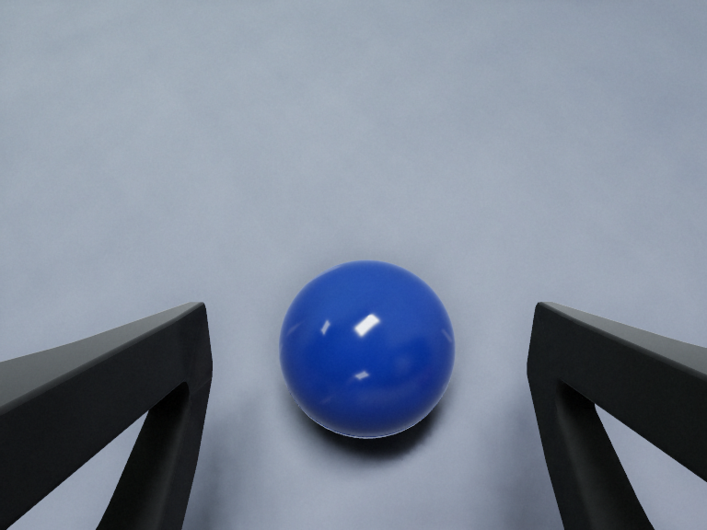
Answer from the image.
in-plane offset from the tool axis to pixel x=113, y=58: Left 2.8 in and up 1.2 in.
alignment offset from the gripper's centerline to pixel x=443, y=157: Right 0.8 in and up 0.4 in.
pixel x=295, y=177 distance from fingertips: 2.7 in.
